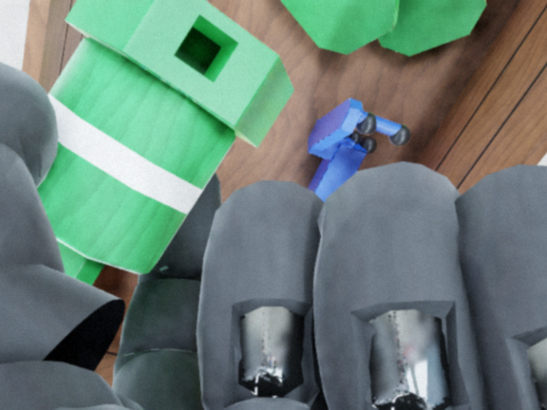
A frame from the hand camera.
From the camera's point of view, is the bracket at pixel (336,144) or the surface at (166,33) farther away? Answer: bracket at pixel (336,144)
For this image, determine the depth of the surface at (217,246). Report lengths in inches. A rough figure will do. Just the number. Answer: 3
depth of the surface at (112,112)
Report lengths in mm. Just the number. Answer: 106
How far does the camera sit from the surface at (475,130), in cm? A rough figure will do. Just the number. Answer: 21
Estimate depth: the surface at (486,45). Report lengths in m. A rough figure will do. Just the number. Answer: 0.21
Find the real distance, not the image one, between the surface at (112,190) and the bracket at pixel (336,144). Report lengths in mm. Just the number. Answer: 135
